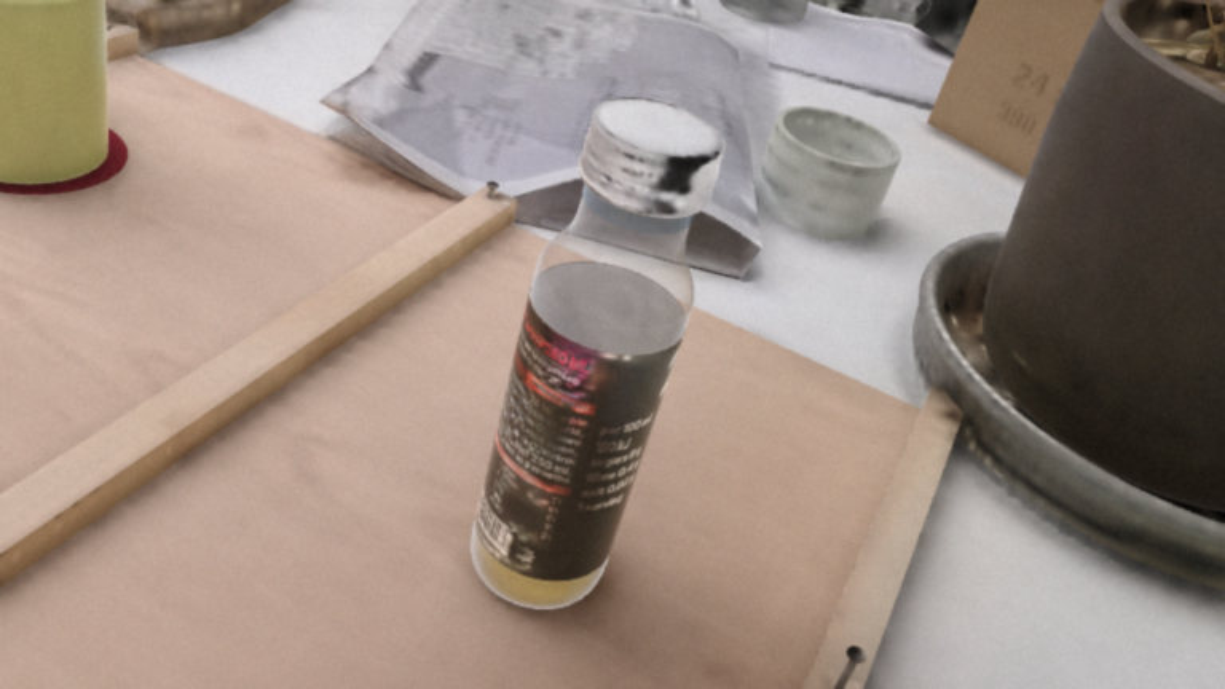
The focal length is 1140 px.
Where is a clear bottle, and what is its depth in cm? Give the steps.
Location: (531, 515)
Edges: (507, 381), (653, 424)
Span in pixels = √((653 − 507)² + (424 − 381)²) = 152 px
Physical span ≈ 5.2 cm
Distance = focal length × physical span ÷ span in pixels = 1140 × 5.2 ÷ 152 = 39.0 cm
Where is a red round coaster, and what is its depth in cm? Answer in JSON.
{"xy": [104, 171], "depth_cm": 59.6}
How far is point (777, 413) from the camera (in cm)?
56.1
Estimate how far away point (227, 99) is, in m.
0.695
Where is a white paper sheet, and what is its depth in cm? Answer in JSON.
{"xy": [870, 42], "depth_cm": 106.7}
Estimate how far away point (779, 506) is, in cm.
50.5
